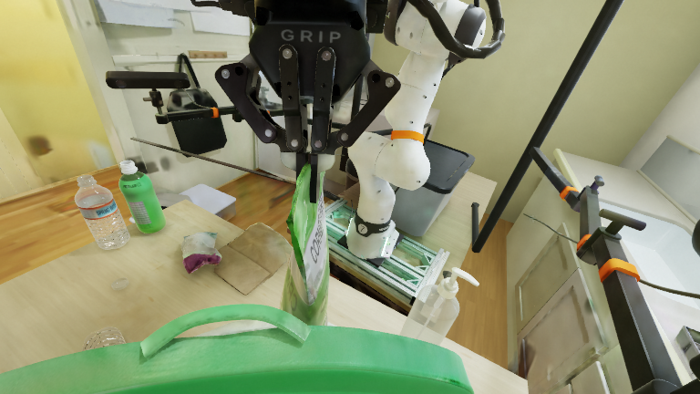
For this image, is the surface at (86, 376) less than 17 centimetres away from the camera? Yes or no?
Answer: Yes
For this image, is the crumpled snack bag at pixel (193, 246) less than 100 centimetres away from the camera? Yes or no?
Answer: Yes
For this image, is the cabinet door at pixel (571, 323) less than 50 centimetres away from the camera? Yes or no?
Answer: No
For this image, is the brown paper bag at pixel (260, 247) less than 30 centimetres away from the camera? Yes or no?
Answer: No
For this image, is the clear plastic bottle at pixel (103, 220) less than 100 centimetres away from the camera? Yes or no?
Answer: Yes
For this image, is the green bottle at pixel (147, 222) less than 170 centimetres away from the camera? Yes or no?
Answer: Yes
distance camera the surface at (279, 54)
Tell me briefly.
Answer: That's 17.1 centimetres.
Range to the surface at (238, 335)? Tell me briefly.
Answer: Somewhere near 12.1 centimetres.
